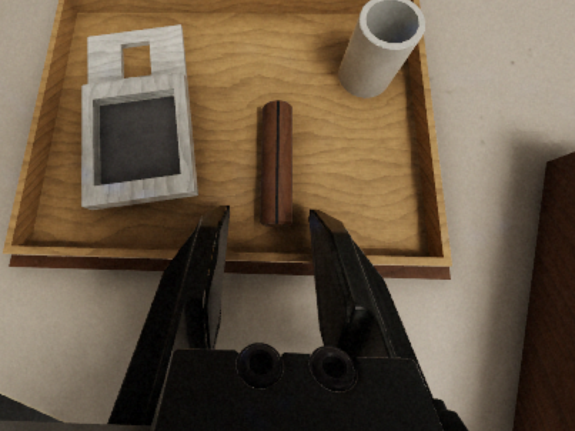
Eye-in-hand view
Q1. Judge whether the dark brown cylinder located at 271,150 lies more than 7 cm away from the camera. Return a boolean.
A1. true

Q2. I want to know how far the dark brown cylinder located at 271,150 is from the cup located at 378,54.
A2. 5.3 cm

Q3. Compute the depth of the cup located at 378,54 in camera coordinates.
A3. 11.7 cm

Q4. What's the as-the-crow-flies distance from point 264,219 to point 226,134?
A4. 4.5 cm

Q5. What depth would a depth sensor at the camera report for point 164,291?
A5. 8.0 cm

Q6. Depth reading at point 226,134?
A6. 13.9 cm

